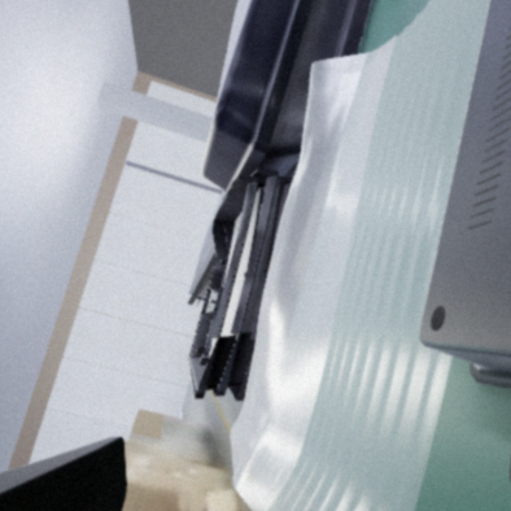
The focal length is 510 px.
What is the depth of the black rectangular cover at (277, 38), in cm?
68.0
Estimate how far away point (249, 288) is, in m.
0.646
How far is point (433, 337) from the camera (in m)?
0.221
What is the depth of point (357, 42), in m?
0.691
